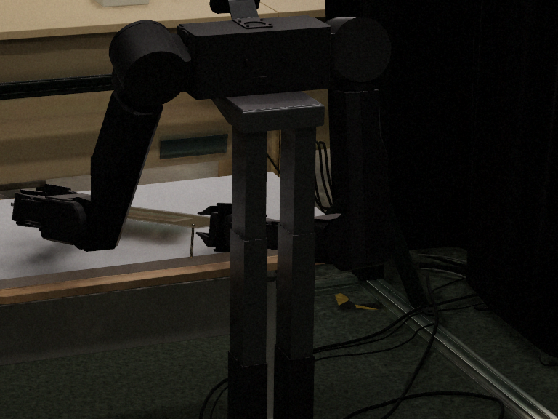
What is the distance between the camera and the spot at (486,134)? -> 4.73m.
Say which is nearer to the lens: the spot at (282,65) or the spot at (543,113). -> The spot at (282,65).
Estimate the distance from the camera to the spot at (202,49). -> 2.93m.
For this image, determine the depth of the spot at (17,285). -> 3.38m.
i need the depth for the spot at (483,267) -> 4.89m.
Say how far the spot at (543,113) is from the spot at (483,267). -> 0.68m.
Say the depth of the spot at (342,302). -> 4.95m.
